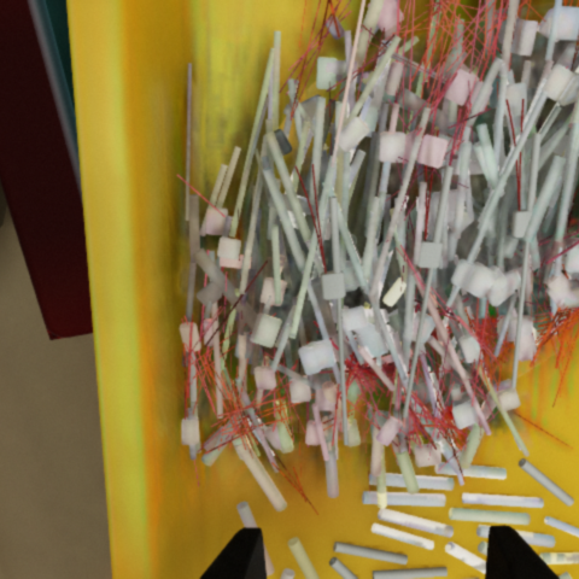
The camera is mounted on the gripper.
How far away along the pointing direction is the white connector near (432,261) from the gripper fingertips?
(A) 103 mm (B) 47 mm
(A)
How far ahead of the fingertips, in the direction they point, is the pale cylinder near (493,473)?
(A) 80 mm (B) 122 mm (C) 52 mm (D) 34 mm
(B)
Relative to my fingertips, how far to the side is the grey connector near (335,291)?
8 mm left
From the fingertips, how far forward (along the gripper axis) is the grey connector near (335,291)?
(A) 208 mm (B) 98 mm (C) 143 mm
(B)
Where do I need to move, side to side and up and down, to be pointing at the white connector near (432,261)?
18 mm right and 2 mm up
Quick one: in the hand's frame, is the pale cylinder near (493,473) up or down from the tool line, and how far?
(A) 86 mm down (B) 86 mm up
(A)
